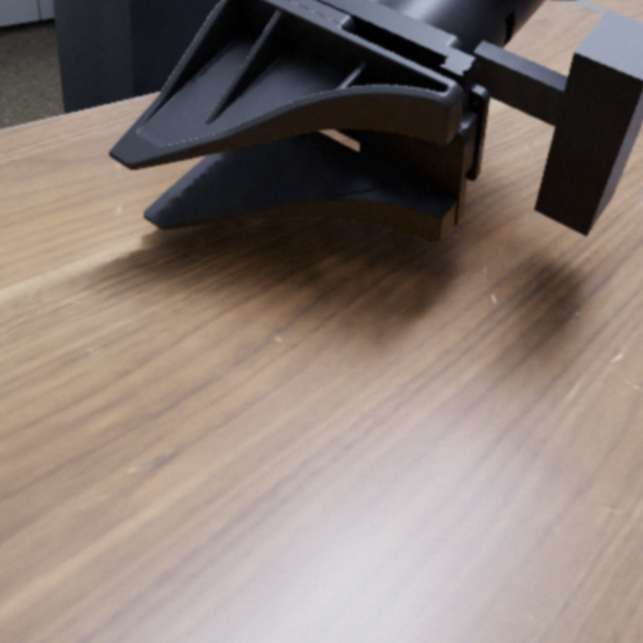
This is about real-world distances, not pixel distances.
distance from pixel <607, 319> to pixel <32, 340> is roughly 22 centimeters
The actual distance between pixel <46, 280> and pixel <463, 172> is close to 16 centimeters.
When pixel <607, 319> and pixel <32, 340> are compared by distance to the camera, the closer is pixel <32, 340>.
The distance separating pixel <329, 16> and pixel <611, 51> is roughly 10 centimeters.
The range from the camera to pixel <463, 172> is 26 centimeters.
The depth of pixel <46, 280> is 27 centimeters.
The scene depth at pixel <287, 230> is 31 centimeters.
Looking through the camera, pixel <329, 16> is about 24 centimeters away.
